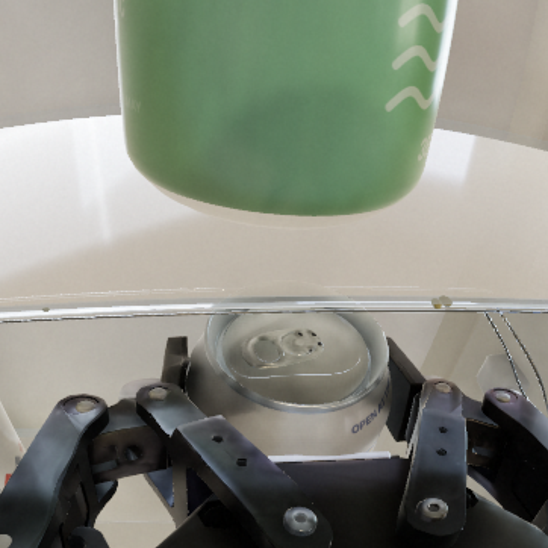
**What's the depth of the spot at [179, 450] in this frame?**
3.6 in

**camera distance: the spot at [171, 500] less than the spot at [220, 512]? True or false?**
False

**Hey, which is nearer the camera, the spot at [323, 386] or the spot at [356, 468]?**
The spot at [356, 468]

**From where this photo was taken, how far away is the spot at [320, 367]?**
5.2 in

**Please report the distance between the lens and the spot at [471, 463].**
4.9 in

